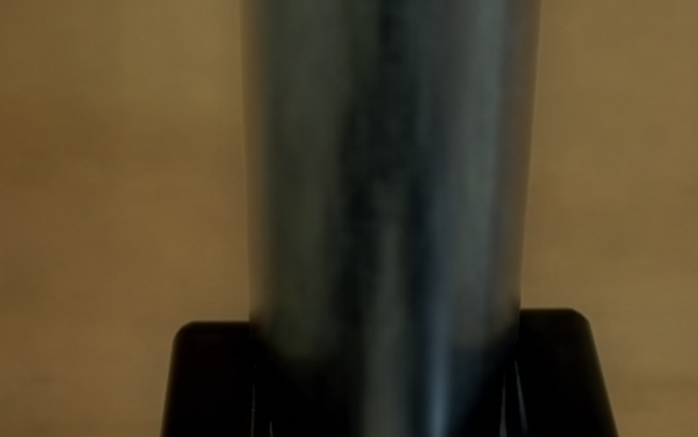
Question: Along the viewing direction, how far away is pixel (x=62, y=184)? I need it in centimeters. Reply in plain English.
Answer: The range from the camera to pixel (x=62, y=184) is 15.1 centimeters.

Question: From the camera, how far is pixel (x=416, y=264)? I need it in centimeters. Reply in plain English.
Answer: The range from the camera to pixel (x=416, y=264) is 9.6 centimeters.

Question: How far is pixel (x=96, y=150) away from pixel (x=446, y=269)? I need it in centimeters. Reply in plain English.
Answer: The Euclidean distance from pixel (x=96, y=150) to pixel (x=446, y=269) measures 6.2 centimeters.

